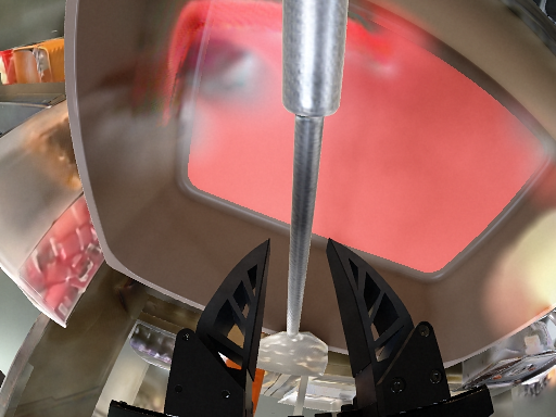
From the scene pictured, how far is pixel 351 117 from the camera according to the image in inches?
10.21

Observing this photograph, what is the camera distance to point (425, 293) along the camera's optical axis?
37.4 centimetres

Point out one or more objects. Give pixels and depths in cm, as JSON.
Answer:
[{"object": "metal utensil", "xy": [313, 74], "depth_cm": 8.8}]

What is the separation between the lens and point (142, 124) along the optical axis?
22.9cm

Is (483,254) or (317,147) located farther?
(483,254)

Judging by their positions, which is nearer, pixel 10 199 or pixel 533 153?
pixel 10 199

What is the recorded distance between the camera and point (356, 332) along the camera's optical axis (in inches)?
3.78

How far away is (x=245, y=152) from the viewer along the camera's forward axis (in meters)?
0.32

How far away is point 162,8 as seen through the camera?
161 millimetres

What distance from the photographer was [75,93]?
0.13 meters

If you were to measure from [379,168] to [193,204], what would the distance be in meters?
0.26

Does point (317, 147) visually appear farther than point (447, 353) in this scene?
No

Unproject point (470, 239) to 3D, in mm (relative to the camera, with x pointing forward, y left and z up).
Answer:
(319, -285, -46)

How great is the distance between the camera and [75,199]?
302 mm

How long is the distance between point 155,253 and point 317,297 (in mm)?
216

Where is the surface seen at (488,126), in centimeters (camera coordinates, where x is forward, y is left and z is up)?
(22.0, -23.3, 9.1)

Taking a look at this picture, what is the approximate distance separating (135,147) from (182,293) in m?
0.17

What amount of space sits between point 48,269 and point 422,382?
0.41 m
